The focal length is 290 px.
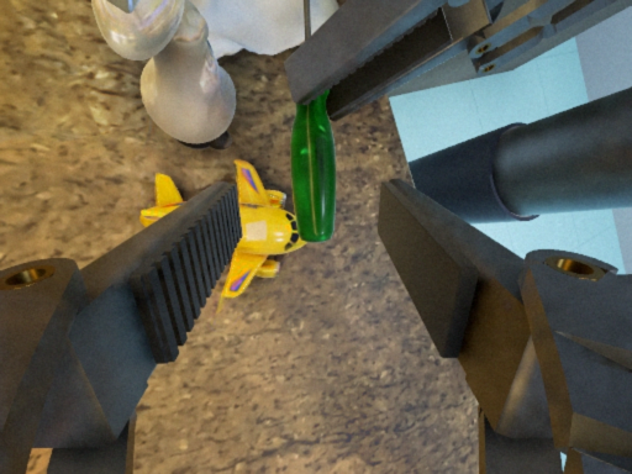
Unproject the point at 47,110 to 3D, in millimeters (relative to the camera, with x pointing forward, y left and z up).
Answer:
(218, 200, 94)

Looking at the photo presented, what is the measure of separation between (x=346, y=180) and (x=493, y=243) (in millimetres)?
263

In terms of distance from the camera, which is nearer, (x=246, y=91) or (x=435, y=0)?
(x=435, y=0)

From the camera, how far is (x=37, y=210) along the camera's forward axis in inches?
8.46

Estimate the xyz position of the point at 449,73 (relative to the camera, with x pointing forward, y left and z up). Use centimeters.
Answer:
(132.4, -60.8, 74.2)

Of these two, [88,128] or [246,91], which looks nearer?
[88,128]

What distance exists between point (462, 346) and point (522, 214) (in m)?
0.575

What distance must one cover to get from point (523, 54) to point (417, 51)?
1838 millimetres

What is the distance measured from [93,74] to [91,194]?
0.308 ft

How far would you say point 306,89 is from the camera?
0.419 ft

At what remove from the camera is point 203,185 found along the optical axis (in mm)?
257

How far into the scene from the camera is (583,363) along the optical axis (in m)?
0.024

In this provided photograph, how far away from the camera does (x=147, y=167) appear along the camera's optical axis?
24.2cm

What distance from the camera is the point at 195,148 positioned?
25.1 centimetres

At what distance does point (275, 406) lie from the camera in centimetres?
27.9

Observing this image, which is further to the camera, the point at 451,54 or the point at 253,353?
the point at 253,353

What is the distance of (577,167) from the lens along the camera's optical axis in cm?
39.2
